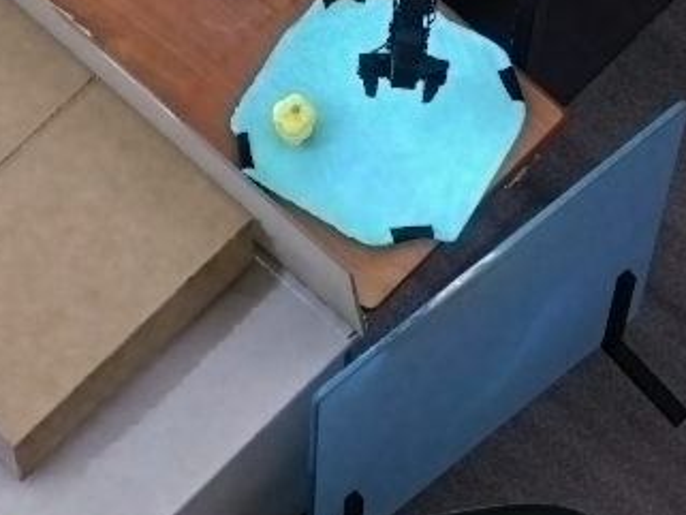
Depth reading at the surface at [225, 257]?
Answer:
Looks like 457 cm.
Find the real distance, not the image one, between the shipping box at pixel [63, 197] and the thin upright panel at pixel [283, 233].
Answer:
Straight line: 26 cm.
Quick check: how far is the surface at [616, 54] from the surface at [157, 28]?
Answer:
83 cm or so.
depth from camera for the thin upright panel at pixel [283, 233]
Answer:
449 cm.
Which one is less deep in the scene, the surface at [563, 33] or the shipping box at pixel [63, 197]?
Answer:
Looks like the shipping box at pixel [63, 197].
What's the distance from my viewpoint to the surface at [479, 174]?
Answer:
Approximately 459 cm.
